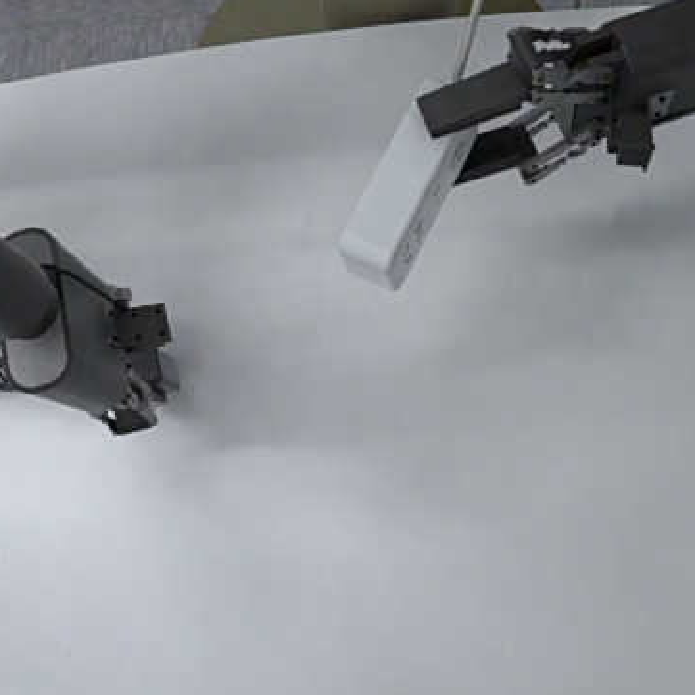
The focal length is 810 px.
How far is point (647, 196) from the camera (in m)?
0.671
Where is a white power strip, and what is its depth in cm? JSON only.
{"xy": [375, 254], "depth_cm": 42.4}
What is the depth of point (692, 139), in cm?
68.2
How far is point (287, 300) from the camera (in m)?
0.681
